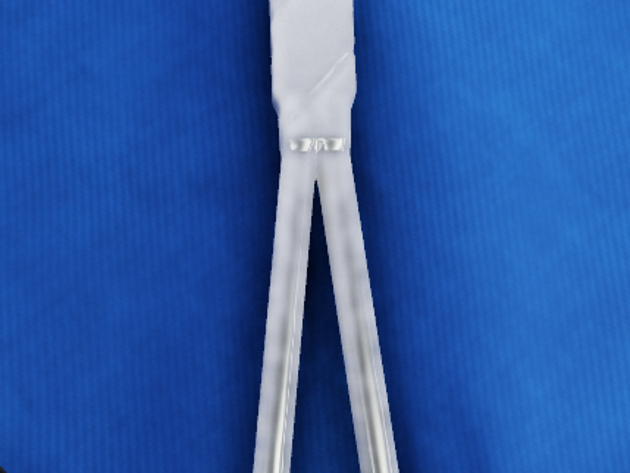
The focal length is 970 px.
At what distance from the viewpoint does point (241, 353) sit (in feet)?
0.342

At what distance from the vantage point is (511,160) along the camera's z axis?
0.366ft

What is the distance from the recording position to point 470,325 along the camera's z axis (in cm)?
10.7

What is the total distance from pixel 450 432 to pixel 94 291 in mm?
41

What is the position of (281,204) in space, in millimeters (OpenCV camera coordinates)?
(-4, -3, 103)

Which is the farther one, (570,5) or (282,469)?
(570,5)

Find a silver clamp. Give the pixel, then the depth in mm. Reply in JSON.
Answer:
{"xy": [313, 15], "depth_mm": 108}

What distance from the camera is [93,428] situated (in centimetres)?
10.1

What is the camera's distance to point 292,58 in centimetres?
10.6

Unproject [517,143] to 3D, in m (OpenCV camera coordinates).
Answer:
(0.023, -0.011, 0.112)

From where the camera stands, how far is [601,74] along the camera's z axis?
0.377 ft

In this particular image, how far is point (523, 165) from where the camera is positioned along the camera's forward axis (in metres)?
0.112

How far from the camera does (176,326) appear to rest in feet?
0.342
